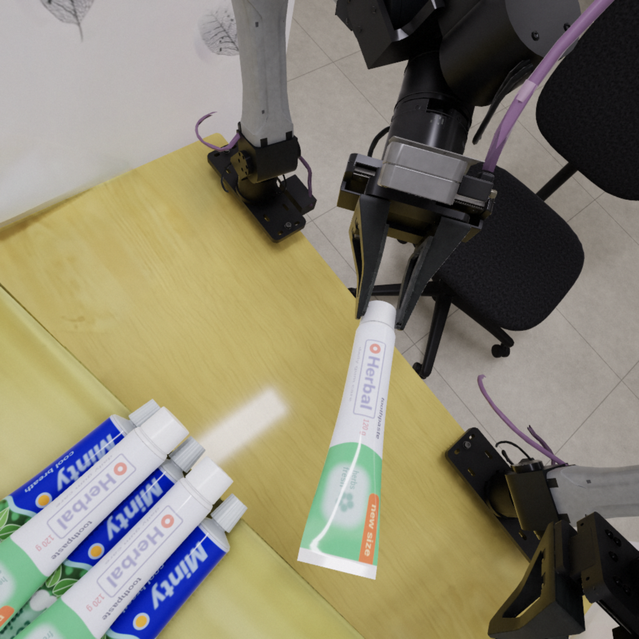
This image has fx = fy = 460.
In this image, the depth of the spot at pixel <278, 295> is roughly 0.772 meters.
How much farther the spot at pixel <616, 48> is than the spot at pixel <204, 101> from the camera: 0.226 meters.
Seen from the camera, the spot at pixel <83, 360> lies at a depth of 0.672 meters.
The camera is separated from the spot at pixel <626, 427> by 1.704 meters.
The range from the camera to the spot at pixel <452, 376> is 1.631 meters.
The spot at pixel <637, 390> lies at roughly 1.771 meters from the camera.
